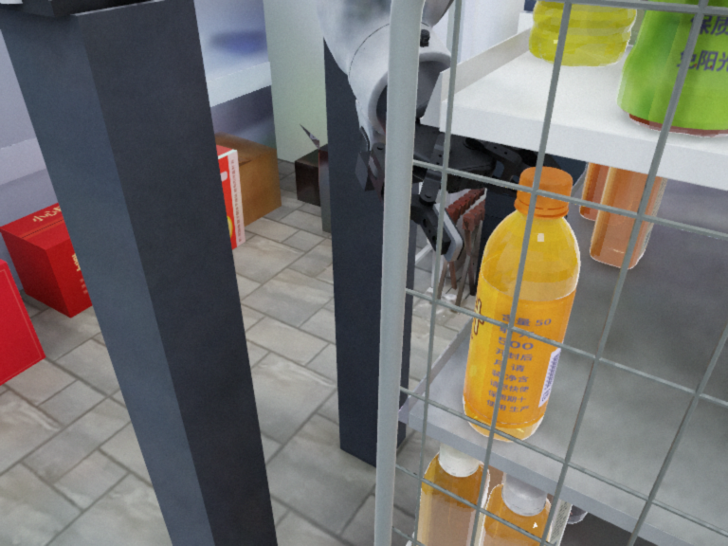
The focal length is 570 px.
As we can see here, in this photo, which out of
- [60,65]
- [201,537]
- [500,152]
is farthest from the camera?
[201,537]

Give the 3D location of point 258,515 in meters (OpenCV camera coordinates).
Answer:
(-0.199, 0.457, 1.084)

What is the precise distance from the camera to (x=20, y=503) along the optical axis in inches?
60.27

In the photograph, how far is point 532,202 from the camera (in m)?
0.303

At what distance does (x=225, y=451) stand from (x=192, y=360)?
0.703ft

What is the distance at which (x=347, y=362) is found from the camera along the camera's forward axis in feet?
4.796

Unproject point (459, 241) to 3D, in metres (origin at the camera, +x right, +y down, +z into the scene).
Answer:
(0.064, -0.021, 0.383)

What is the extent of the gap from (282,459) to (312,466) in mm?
90

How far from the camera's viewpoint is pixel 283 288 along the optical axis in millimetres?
2350

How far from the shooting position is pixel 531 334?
0.345 m

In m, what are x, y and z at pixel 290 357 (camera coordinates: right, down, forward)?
(-0.256, 0.296, 2.003)

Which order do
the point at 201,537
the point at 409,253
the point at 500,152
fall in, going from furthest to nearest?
the point at 409,253 → the point at 201,537 → the point at 500,152

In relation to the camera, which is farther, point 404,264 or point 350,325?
point 350,325

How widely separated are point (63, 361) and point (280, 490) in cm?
96.5

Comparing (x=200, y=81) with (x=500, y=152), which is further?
(x=200, y=81)

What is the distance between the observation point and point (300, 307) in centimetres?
224.3

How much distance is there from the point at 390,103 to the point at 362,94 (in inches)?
7.35

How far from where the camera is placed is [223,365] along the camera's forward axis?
2.803 feet

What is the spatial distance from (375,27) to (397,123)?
0.691 ft

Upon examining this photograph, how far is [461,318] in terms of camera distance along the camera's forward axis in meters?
2.180

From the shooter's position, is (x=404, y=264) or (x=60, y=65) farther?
(x=60, y=65)

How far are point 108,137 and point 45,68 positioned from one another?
96 millimetres

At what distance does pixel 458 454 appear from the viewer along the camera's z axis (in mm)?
475
